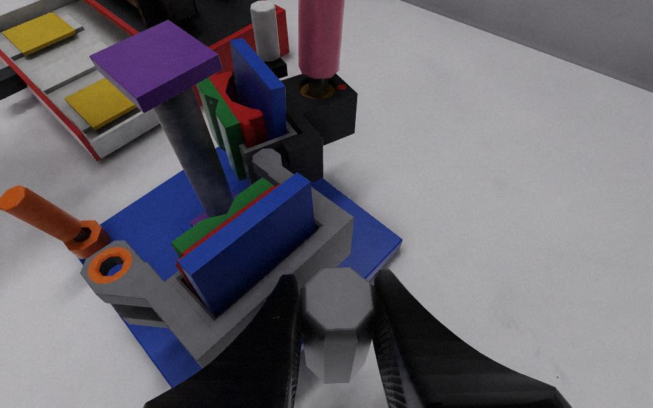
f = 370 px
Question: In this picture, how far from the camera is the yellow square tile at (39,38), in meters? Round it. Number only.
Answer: 0.35

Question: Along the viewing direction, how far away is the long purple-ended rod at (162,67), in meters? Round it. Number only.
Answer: 0.12

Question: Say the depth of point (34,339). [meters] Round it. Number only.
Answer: 0.21

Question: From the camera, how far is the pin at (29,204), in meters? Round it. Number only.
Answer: 0.18

